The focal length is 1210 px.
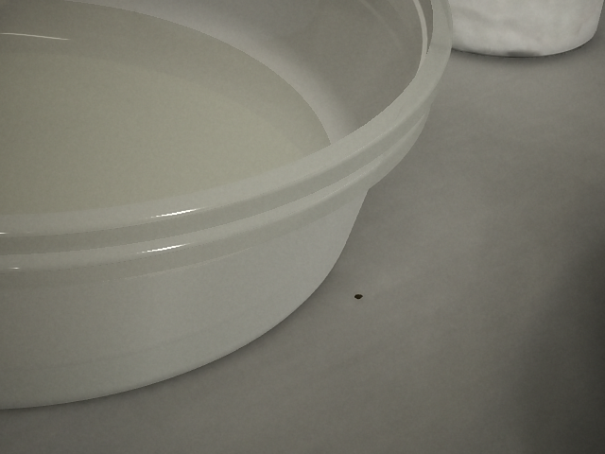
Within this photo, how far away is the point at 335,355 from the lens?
34.4cm

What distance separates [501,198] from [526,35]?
0.396 feet

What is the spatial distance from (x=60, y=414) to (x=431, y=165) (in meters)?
0.182

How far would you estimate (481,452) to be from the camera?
1.038 ft

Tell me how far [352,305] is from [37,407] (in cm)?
10.0

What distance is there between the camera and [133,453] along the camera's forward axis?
30.4 centimetres

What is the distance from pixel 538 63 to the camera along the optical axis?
52.4 cm

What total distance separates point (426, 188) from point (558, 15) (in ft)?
0.450

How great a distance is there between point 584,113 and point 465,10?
2.74 inches

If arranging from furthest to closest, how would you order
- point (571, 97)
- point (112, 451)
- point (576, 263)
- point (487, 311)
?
point (571, 97)
point (576, 263)
point (487, 311)
point (112, 451)

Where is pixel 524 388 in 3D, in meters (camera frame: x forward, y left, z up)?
(0.340, -0.062, -0.045)

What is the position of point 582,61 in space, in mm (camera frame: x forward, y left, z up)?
(530, -122, 72)

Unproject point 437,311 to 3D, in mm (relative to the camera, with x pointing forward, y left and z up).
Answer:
(366, -41, -26)

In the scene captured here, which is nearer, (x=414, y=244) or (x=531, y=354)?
(x=531, y=354)

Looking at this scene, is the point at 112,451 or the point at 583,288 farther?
the point at 583,288

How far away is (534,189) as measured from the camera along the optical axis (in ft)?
1.421

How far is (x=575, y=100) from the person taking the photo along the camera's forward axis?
19.56 inches

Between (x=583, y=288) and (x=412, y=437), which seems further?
(x=583, y=288)

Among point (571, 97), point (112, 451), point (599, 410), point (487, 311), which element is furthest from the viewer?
point (571, 97)

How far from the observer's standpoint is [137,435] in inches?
12.19

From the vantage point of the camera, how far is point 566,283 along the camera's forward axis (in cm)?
38.6

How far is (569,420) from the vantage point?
0.330 m
